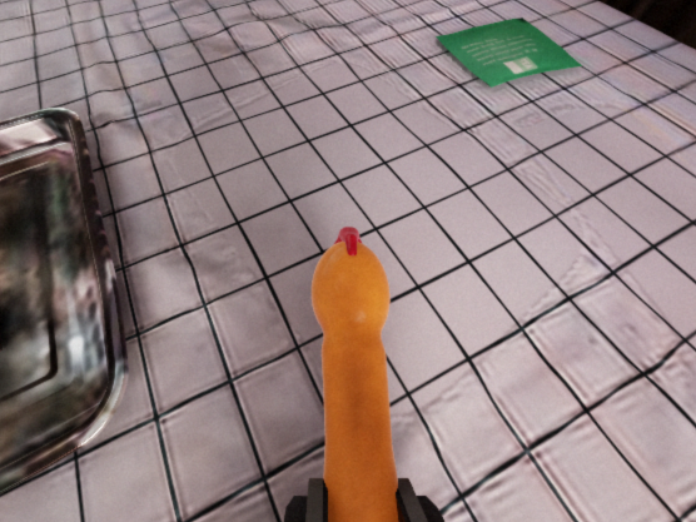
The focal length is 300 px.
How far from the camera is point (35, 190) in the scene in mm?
197

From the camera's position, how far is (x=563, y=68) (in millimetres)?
295

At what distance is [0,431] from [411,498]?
19.4 centimetres

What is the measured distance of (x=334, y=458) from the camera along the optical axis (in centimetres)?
10.0

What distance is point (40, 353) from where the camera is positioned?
0.480ft

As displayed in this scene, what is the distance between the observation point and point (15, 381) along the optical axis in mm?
139

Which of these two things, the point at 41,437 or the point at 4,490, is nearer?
the point at 4,490

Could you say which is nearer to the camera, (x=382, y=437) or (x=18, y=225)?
(x=382, y=437)

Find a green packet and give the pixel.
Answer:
(497, 59)

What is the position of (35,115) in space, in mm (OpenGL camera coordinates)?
(-239, 109, -208)

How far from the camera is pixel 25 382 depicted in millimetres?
139

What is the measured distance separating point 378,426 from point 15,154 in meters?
0.32

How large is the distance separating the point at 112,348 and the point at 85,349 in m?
0.03

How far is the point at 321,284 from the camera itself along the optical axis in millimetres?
123

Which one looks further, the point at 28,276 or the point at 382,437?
the point at 28,276

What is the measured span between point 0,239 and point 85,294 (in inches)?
3.24

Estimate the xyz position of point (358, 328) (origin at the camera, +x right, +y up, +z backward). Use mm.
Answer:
(3, -27, -116)

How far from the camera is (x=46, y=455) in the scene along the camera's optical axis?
0.11m

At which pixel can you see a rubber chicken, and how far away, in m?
[351, 321], 0.116 m
